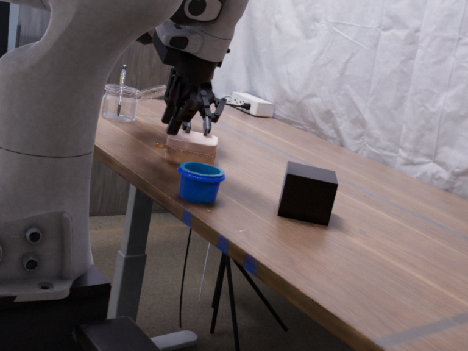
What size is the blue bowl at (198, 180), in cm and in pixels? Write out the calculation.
True span ≈ 6.7 cm
Opposite edges: (179, 183), (220, 183)
Span in the image = 220 - 179 = 41 px
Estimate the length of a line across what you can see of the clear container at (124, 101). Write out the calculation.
True span ≈ 8.2 cm
Opposite edges: (134, 87), (134, 120)
Span in the image = 120 - 87 = 33 px
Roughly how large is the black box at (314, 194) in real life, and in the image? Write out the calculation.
True span ≈ 8.9 cm
Opposite edges: (282, 188), (334, 199)
Span in the image = sqrt((334 - 282)^2 + (199 - 188)^2) = 53 px
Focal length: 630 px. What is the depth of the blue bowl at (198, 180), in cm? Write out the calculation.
Depth = focal length * true span / span in the image = 630 * 6.7 / 41 = 103.0 cm
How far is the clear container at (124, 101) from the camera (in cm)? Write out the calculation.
Depth = focal length * true span / span in the image = 630 * 8.2 / 33 = 156.5 cm
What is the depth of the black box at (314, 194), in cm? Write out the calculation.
Depth = focal length * true span / span in the image = 630 * 8.9 / 53 = 105.8 cm
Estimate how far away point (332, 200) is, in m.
1.04
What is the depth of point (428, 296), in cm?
85.8
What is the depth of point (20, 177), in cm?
62.4
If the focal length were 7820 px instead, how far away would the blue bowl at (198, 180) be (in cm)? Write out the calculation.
Depth = focal length * true span / span in the image = 7820 * 6.7 / 41 = 1277.9 cm
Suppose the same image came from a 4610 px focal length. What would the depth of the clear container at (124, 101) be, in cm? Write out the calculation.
Depth = focal length * true span / span in the image = 4610 * 8.2 / 33 = 1145.5 cm
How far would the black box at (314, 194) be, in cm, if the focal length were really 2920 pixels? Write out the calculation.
Depth = focal length * true span / span in the image = 2920 * 8.9 / 53 = 490.3 cm
